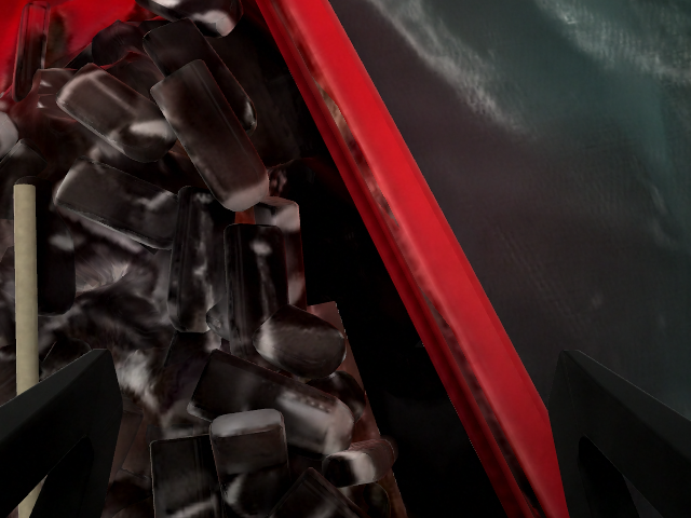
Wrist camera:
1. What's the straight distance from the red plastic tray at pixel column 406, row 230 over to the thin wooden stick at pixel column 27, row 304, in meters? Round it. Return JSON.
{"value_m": 0.11}
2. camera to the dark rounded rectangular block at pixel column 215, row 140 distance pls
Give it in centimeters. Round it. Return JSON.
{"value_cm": 19}
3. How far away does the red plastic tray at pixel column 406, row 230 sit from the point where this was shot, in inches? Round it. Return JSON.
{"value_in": 7}
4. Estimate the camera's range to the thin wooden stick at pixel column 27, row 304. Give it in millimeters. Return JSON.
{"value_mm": 193}
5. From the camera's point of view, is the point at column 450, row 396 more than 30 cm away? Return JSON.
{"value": false}
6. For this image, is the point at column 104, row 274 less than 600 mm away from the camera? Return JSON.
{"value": true}
